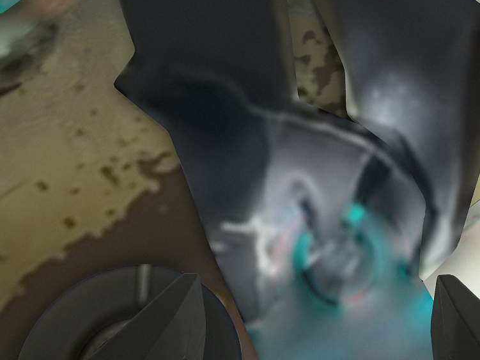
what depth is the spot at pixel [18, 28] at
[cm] Its depth is about 20.4 cm.
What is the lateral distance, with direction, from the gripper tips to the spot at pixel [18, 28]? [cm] It's 10.1 cm left.
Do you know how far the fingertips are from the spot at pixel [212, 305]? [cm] It's 4.9 cm.
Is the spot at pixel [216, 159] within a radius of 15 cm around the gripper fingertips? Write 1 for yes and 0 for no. 1
